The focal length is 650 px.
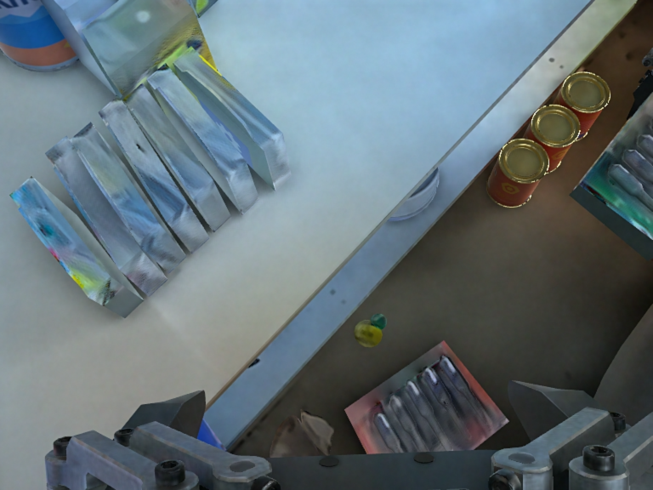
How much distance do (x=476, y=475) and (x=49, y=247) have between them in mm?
242

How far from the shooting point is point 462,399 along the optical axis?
65.7cm

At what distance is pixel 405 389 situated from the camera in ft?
2.169

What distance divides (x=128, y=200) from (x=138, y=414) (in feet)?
0.545

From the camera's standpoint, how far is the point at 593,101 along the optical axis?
74.8 centimetres

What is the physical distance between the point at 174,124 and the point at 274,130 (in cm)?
7.3

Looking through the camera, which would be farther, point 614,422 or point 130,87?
point 130,87

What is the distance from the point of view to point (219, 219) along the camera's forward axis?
0.371 meters

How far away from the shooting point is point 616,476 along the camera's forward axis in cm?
11.3

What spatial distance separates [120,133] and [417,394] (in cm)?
42.9

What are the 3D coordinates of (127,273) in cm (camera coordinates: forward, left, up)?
(32.2, 9.8, -1.4)

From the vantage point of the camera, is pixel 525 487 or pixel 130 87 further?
pixel 130 87

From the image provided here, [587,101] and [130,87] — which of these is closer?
[130,87]

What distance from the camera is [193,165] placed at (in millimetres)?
332

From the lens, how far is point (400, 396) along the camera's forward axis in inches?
26.00

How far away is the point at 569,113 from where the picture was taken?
0.742 m

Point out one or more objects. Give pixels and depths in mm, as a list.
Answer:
- red tin (528, 156): 726 mm
- thin packet (191, 127): 340 mm
- red box (396, 416): 650 mm

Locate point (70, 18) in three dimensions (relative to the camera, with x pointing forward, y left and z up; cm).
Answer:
(32.7, 12.9, 11.4)
